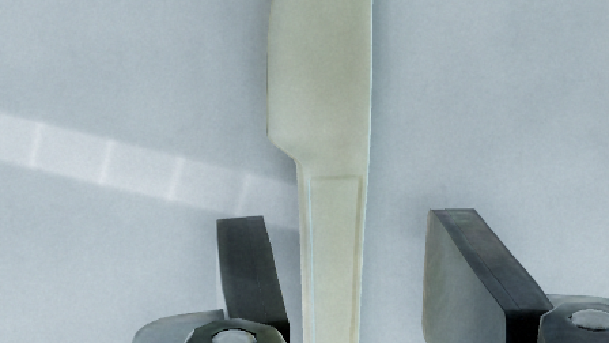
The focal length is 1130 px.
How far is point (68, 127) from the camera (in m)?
0.18
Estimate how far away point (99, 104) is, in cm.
18.0
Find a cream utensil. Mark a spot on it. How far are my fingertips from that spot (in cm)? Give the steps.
Where the fingertips would meet: pixel (342, 276), depth ~ 17.2 cm
Cream utensil: pixel (317, 80), depth ~ 17.8 cm
Ahead = object depth - fingertip depth = 17.8 - 17.2 = 0.6 cm
Right of the fingertips ~ -0.3 cm
Down from the fingertips ~ -3.0 cm
Distance = sqrt(ahead**2 + right**2 + down**2) = sqrt(0.6**2 + (-0.3)**2 + (-3.0)**2) = 3.1 cm
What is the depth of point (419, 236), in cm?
19.2
